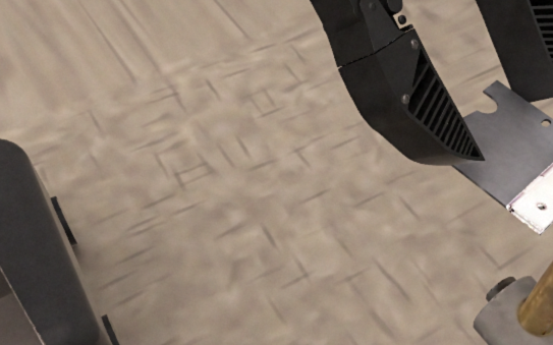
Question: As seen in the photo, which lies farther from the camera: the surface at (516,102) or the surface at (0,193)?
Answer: The surface at (0,193)

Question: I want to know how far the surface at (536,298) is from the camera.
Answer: Approximately 340 millimeters

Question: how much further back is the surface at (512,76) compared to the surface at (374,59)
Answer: Approximately 59 millimeters

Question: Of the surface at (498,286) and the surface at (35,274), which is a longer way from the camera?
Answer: The surface at (35,274)

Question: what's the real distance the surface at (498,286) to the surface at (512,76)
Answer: Approximately 161 millimeters

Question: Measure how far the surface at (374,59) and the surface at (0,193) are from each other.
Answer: Approximately 962 millimeters

